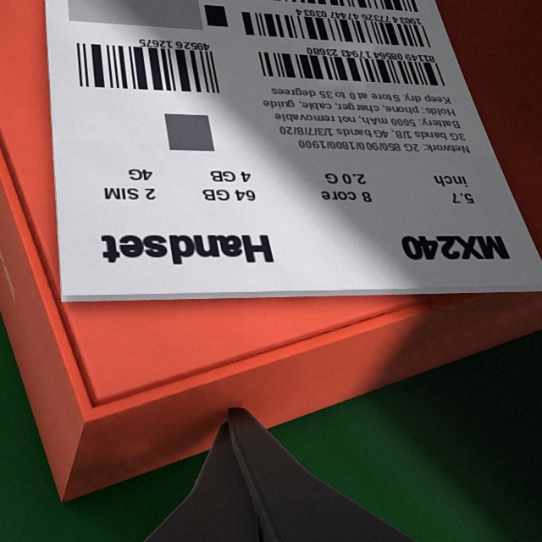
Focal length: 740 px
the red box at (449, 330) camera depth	136 mm.
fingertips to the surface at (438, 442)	58 mm.
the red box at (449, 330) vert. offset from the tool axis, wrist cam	13 mm up.
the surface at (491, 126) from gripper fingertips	75 mm.
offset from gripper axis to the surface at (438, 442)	46 mm right, 21 mm down.
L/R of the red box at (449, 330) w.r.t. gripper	Right.
